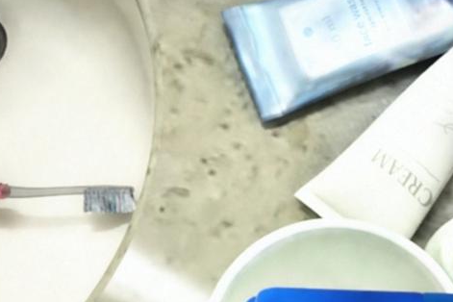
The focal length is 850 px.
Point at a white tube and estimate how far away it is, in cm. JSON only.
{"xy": [368, 184], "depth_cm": 32.6}
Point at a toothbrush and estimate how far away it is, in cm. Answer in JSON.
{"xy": [94, 203], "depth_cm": 43.0}
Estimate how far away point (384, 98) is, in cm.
35.8
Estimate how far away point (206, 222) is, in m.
0.335
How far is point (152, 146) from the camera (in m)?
0.347
